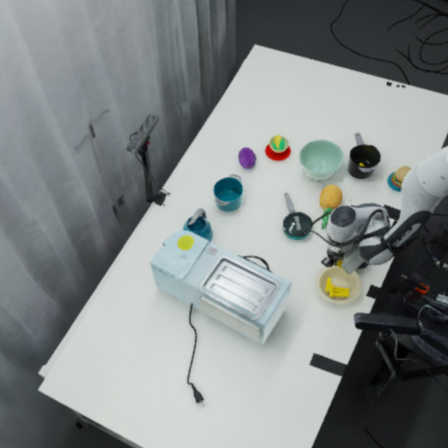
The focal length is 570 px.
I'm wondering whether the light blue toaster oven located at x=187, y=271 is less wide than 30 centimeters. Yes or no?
Yes
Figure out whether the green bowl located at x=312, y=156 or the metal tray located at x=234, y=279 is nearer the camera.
The metal tray
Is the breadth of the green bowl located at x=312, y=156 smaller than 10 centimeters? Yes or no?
No
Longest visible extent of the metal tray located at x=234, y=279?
Approx. 23 centimeters
